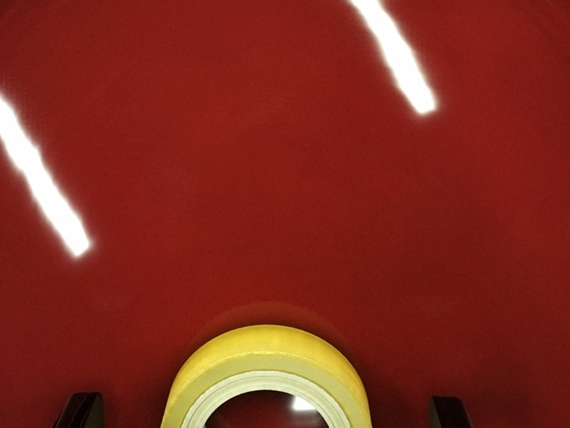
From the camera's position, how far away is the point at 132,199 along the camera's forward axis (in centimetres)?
19.3

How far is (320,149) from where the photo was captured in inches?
7.47

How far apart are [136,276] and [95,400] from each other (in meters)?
0.027

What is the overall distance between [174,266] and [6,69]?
53 millimetres

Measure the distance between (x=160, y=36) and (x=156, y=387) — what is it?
7.6cm

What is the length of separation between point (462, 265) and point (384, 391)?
3.3 centimetres

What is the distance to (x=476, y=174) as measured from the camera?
191 mm

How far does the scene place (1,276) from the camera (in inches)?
7.83

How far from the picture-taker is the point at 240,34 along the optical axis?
185 mm

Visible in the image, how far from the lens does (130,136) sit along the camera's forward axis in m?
0.190

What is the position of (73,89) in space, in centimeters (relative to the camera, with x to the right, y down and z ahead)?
(-4.3, -2.5, 18.8)

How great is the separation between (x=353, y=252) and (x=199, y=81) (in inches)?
1.89

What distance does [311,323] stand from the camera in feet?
0.654

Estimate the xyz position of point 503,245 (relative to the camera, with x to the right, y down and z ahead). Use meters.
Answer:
(0.046, 0.007, 0.195)

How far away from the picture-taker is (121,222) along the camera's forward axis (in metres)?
0.194

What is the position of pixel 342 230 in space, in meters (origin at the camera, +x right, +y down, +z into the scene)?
(0.012, 0.003, 0.194)

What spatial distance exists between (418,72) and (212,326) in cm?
6.9

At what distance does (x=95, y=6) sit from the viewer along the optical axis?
0.184 metres
